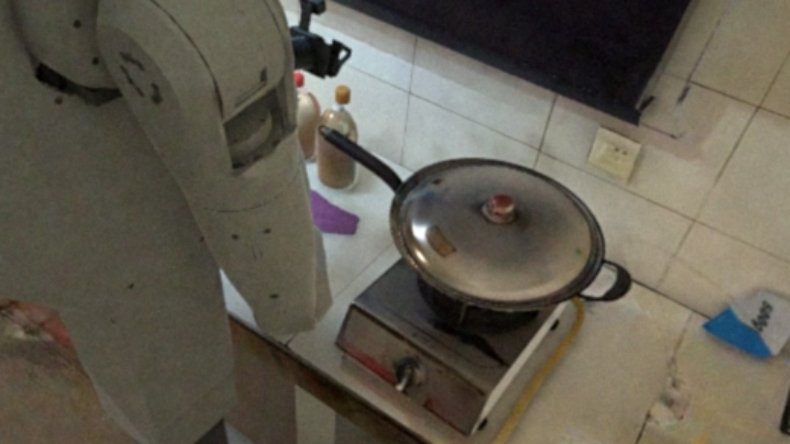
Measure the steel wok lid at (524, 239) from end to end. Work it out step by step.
Real size ≈ 32.8 cm
Edge pixels: (398, 218), (595, 251)
Size in pixels = √((595 - 398)² + (251 - 218)²) = 200 px
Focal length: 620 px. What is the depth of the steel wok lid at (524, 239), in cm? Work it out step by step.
Distance = focal length · real size / size in pixels = 620 · 32.8 / 200 = 101.7 cm
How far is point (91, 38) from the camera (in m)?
0.490
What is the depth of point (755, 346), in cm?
120.8
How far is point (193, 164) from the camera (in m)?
0.508
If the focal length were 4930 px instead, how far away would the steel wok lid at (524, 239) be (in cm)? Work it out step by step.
Distance = focal length · real size / size in pixels = 4930 · 32.8 / 200 = 808.5 cm
